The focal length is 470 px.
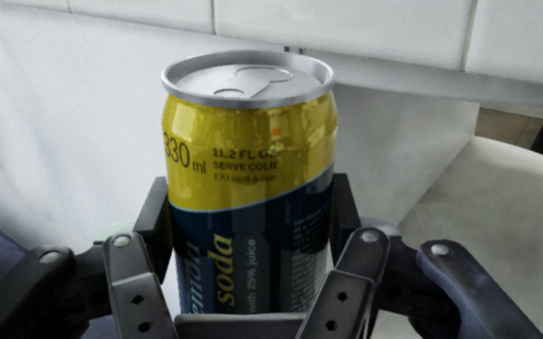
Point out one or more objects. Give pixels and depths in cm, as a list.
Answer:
- yellow can (268, 202): 13.5 cm

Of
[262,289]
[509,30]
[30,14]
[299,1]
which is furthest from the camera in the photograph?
[30,14]

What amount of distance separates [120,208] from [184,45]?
0.717 ft

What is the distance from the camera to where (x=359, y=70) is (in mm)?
266

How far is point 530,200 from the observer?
0.60 meters

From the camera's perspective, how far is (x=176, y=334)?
0.10 m

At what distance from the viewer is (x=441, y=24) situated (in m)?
0.22

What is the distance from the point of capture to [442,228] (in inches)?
21.75

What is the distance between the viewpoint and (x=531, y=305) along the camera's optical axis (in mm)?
441

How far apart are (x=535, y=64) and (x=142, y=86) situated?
287 millimetres

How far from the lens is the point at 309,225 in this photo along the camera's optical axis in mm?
147

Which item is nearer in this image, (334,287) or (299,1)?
(334,287)

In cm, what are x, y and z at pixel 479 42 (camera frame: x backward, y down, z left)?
(-21.1, -5.7, -9.4)

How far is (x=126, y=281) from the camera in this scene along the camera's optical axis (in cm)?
11.3

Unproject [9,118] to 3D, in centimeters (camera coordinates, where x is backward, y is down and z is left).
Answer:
(-56.2, -6.2, 31.5)

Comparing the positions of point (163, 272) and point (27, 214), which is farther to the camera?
point (27, 214)

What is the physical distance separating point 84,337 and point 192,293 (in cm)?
32.2

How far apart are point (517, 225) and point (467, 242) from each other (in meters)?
0.08
